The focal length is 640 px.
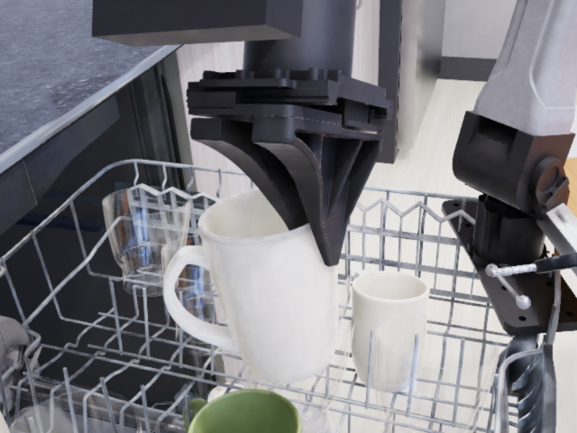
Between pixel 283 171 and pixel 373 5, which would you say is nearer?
pixel 283 171

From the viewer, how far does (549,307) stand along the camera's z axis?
544 millimetres

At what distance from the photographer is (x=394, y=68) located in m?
2.031

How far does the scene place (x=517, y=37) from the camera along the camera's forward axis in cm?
49.4

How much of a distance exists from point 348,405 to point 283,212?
0.303 m

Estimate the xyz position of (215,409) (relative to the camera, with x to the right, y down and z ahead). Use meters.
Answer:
(-0.055, 0.147, 0.489)

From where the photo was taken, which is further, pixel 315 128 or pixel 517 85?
pixel 517 85

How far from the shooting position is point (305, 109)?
0.290 meters

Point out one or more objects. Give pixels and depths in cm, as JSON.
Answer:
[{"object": "dishwasher rack", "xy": [11, 355], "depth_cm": 61.7}, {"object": "white cup", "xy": [270, 302], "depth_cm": 37.0}]

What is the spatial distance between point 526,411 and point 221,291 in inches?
11.20

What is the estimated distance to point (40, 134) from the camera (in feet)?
1.703

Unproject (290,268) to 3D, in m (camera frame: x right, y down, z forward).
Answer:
(0.001, 0.029, 0.362)

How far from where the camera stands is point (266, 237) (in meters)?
0.353

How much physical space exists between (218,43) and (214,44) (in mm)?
15

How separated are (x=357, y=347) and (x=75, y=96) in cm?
34.5

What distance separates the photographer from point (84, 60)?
0.664 m

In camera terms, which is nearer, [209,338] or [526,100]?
[209,338]

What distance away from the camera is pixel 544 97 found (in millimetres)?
488
